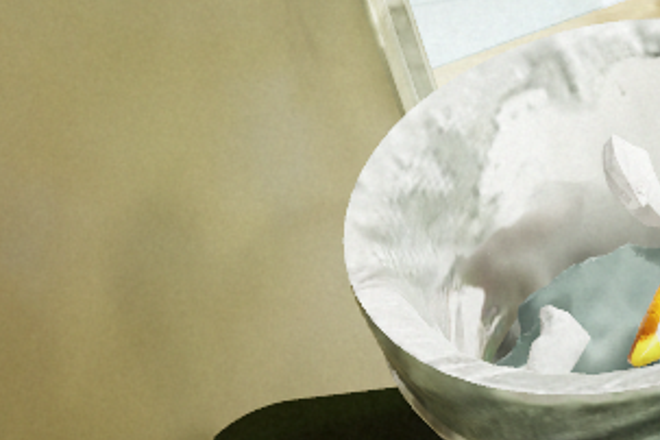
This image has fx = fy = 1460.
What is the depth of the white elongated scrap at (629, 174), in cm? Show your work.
True size ≈ 5.3 cm
Edge pixels: (612, 135), (651, 226)
Size in the image = √((651 − 612)² + (226 − 135)²) = 99 px
Depth = focal length × true size / size in the image = 1460 × 5.3 / 99 = 78.2 cm
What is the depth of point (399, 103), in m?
1.783
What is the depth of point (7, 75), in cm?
86.7
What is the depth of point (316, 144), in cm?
144.2
